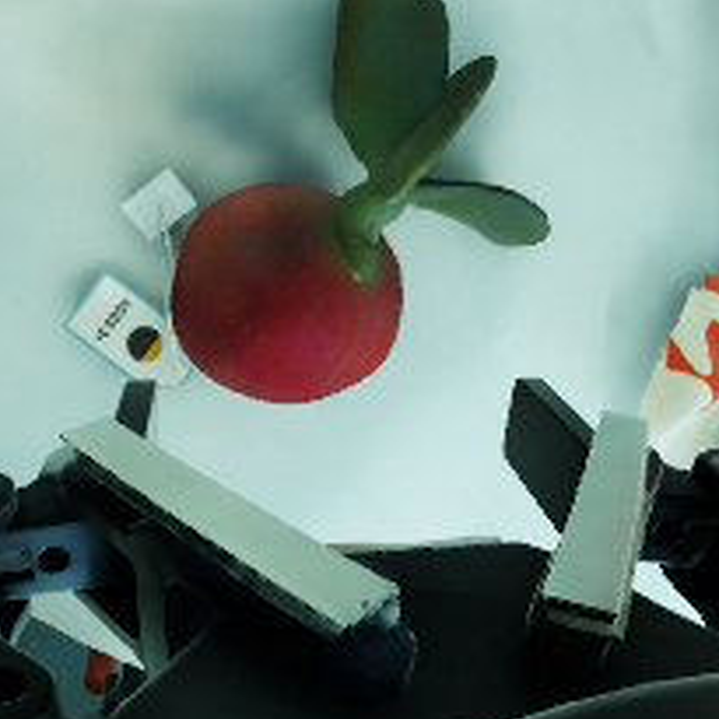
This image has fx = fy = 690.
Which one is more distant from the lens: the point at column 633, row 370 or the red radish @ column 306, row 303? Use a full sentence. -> Of the point at column 633, row 370 and the red radish @ column 306, row 303, the more remote from the camera is the point at column 633, row 370.
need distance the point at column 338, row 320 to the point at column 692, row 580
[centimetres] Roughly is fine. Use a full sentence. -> Between the point at column 338, row 320 and the point at column 692, row 580, the distance is 13 centimetres.
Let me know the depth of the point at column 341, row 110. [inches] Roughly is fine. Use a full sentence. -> Seen from the camera, the point at column 341, row 110 lies at a depth of 10 inches.
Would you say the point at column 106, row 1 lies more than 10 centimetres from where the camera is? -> Yep.
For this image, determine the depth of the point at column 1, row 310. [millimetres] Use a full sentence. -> Measured from the camera, the point at column 1, row 310 is 257 millimetres away.
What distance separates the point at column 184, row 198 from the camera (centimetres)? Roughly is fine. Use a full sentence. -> The point at column 184, row 198 is at a depth of 25 centimetres.
